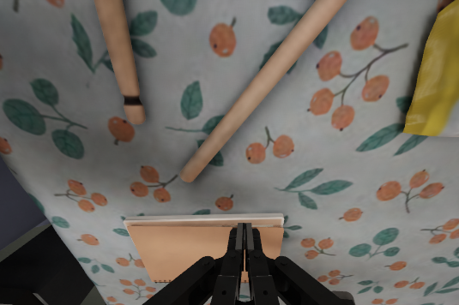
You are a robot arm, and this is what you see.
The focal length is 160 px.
<question>the wooden dowel located at (226,126) relative to the jaws, all three axes please
Roughly is fine.</question>
<answer>It needs 1 inch to the left, 4 inches up and 1 inch forward.</answer>
<question>how far do I still have to push forward to be even with the surface at (53,190)
Roughly is fine.</question>
<answer>2 inches along the approach axis.</answer>
<question>From the fingertips, how would one move along the gripper's axes to arrive at the surface at (426,44)? Roughly is fine.</question>
<answer>5 inches to the right, 6 inches up and 1 inch forward from the fingertips.</answer>
